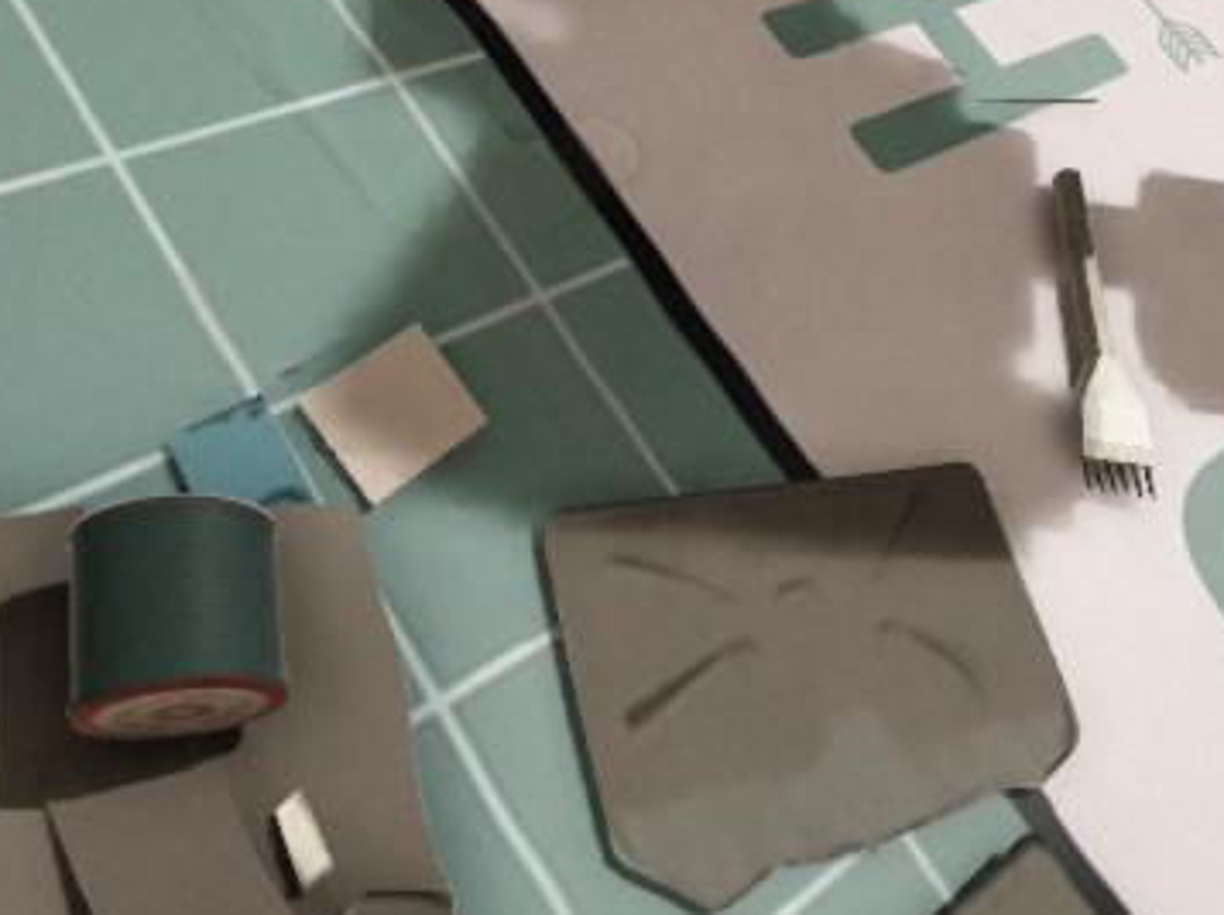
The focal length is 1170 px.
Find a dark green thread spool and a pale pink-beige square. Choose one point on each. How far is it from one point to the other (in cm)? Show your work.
Dark green thread spool: pixel (200, 560), depth ≈ 14.9 cm
Pale pink-beige square: pixel (378, 426), depth ≈ 19.7 cm
Difference across the image ≈ 2.1 cm
Depth difference = 19.7 - 14.9 = 4.8 cm
Distance = sqrt(difference across the image^2 + depth difference^2) = sqrt(2.1^2 + 4.8^2) = 5.2 cm
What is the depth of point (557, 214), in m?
0.233
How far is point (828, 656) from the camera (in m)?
0.206
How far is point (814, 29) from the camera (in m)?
0.286
